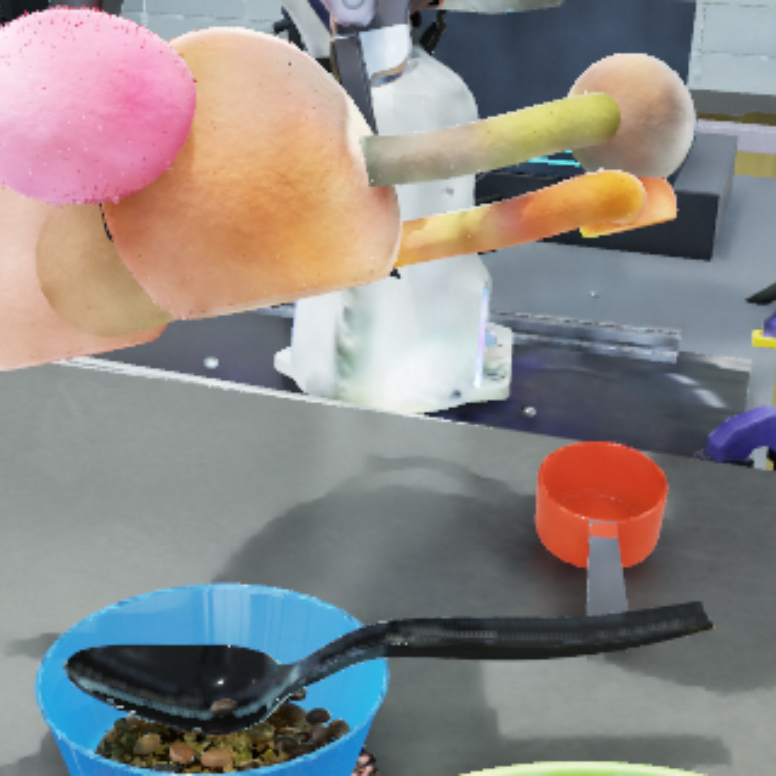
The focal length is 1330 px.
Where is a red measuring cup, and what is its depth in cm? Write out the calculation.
Location: (595, 495)
Edge pixels: (536, 528), (658, 528)
Size in the image = 658 - 536 = 122 px
Real size ≈ 5.8 cm
Depth = focal length × real size / size in the image = 1330 × 5.8 / 122 = 63.2 cm
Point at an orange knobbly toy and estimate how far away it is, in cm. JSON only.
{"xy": [243, 134], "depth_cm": 28.2}
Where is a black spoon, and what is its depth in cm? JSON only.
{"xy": [178, 702], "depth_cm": 47.4}
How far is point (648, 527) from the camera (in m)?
0.621
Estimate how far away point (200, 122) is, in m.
0.282
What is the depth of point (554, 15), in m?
1.456
